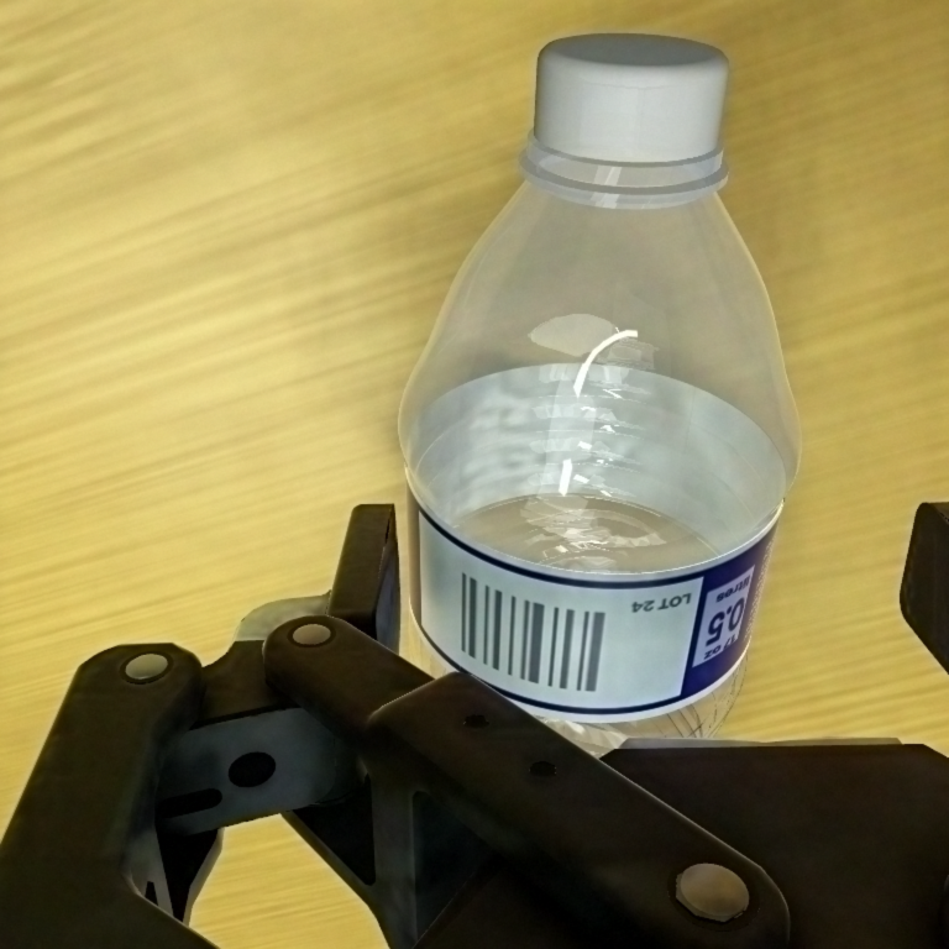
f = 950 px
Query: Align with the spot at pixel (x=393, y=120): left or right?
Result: left
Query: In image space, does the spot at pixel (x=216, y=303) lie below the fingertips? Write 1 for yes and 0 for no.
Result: 0
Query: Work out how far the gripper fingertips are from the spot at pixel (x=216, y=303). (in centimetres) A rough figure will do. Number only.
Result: 9
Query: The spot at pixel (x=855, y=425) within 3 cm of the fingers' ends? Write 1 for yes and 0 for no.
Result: 0
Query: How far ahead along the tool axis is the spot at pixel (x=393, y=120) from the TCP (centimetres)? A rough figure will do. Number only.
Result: 2
